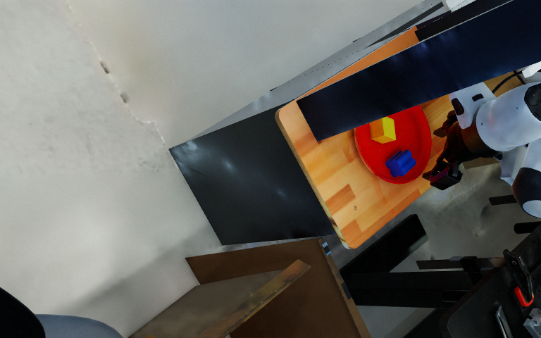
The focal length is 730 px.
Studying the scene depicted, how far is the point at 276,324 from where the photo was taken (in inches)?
65.43

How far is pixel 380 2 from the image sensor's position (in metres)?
2.20

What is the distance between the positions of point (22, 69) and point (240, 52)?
564 mm

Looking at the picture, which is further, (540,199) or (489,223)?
(489,223)

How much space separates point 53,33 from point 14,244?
19.31 inches

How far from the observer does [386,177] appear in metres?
1.38

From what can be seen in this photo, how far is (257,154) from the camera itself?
1484 millimetres

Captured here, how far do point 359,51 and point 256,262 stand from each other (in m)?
0.51

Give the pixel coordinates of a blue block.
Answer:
[403,164]

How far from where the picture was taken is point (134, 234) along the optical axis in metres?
1.72

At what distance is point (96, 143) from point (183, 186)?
237 mm

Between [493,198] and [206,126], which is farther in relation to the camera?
[206,126]

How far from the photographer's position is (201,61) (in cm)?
187.0

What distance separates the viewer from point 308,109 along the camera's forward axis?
4.212 feet

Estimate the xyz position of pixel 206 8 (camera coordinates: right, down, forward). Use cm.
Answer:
(-16.7, -41.5, 189.9)

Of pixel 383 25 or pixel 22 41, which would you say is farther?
pixel 383 25

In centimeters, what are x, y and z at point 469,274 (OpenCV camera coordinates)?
(37.7, 20.1, 138.7)

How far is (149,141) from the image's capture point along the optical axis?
69.66 inches
